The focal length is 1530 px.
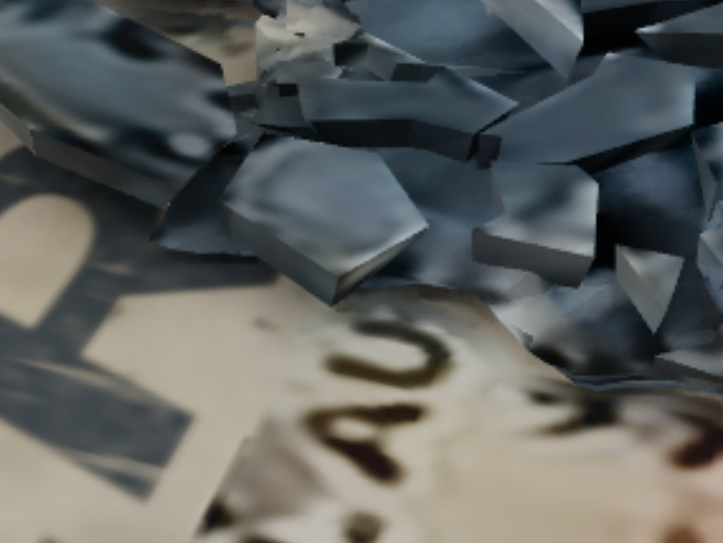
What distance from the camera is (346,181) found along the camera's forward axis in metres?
0.146

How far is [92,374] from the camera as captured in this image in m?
0.136

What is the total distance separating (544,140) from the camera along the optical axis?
143mm

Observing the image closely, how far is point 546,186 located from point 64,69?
0.162ft

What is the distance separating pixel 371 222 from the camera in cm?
14.2

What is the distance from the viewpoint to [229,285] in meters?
0.144

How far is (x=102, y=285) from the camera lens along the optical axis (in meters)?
0.144

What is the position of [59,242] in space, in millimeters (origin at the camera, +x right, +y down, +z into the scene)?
(-30, -3, 149)

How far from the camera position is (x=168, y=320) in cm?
14.1

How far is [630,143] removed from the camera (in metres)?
0.141

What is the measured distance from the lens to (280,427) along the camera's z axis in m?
0.131

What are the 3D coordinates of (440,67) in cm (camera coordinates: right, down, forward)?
(0.8, -2.1, 15.4)

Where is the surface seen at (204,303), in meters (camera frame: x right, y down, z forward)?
(-0.015, 0.003, 0.143)
